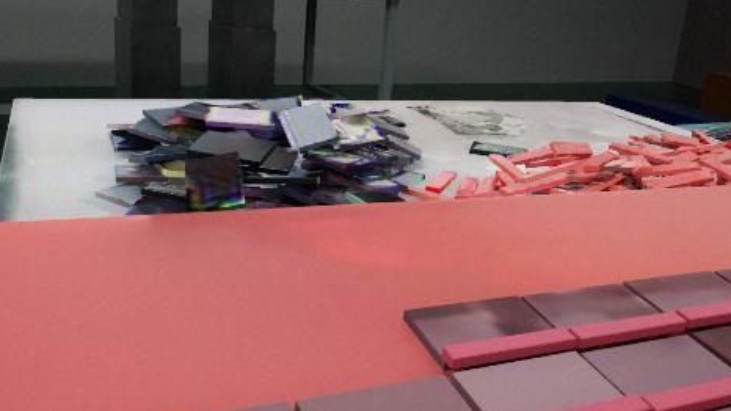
The distance between the lens and the dark flat square chip seen at (200, 148) is 0.287 m.
Between the point at (334, 135) and the point at (256, 383), the one that comes first in depth is the point at (256, 383).
Seen from the camera, the point at (612, 239) lies at a depth of 0.216 m.
Along the camera's viewing axis, the point at (35, 228) is 0.185 m out.
From the dark flat square chip seen at (200, 148) to the point at (612, 239) it is 0.157 m.
From the viewpoint of this photo, the point at (648, 294) is 0.182 m away.
From where the picture was taken, the point at (408, 248) is about 0.196 m away.
